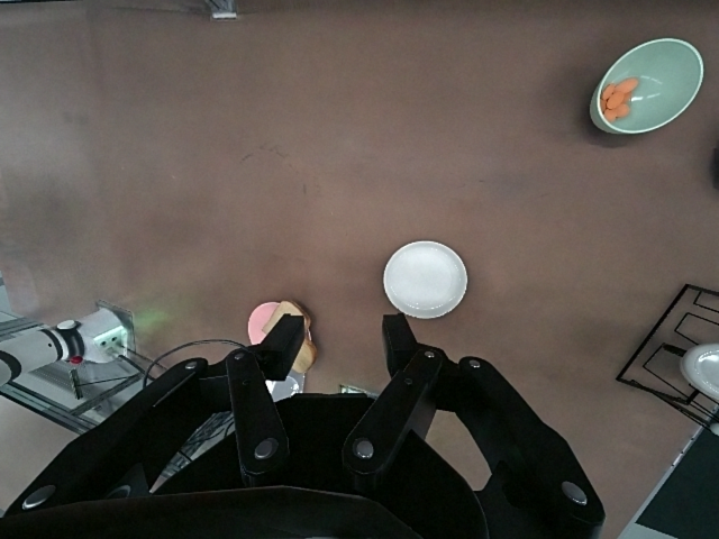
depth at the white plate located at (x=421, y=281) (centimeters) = 52.5
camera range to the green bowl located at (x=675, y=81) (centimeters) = 33.5
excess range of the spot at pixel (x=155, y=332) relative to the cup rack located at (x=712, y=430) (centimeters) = 47.7
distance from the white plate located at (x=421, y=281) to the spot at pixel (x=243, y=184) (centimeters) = 53.2
